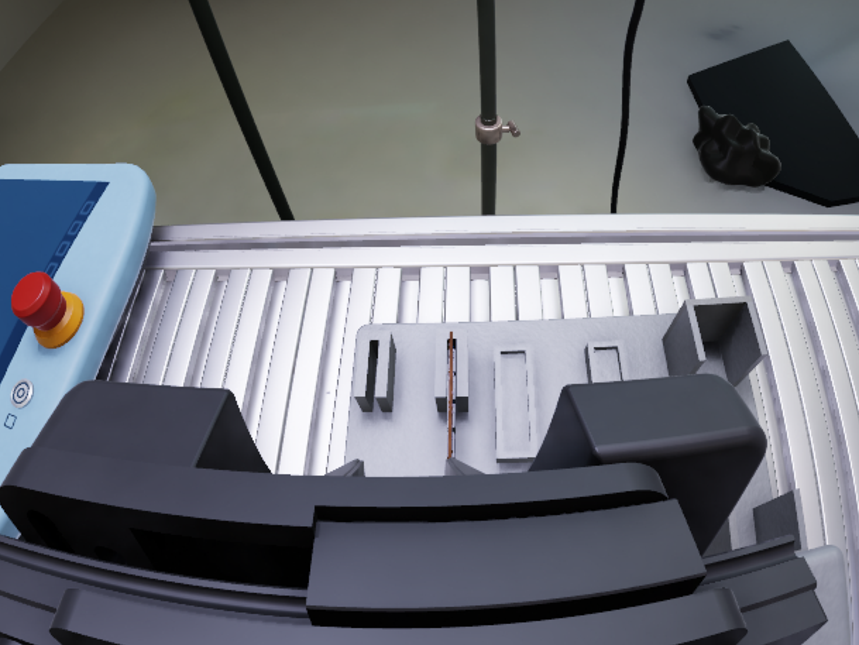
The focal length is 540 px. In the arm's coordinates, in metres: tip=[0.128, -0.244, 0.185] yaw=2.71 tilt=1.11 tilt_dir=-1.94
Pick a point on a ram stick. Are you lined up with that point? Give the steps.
Ram stick: pixel (449, 419)
Going straight down, the gripper lands at: (427, 514)
Offset right in the image ≈ 0.012 m
Offset up in the image ≈ 0.035 m
Image right, in the arm's axes = (cos(yaw), sin(yaw)) = (cos(2.71), sin(2.71)) = (-0.908, 0.418)
Image up, in the arm's axes = (-sin(yaw), cos(yaw)) = (-0.418, -0.908)
Move = offset right × image right + offset up × image up = 0.012 × (-0.908, 0.418) + 0.035 × (-0.418, -0.908) = (-0.026, -0.027) m
Target = tip + move = (0.128, -0.244) + (-0.026, -0.027) = (0.102, -0.271) m
Length of the move = √((-0.026)² + (-0.027)²) = 0.037 m
Lined up (within 0.02 m)? 0.037 ≥ 0.02, so no
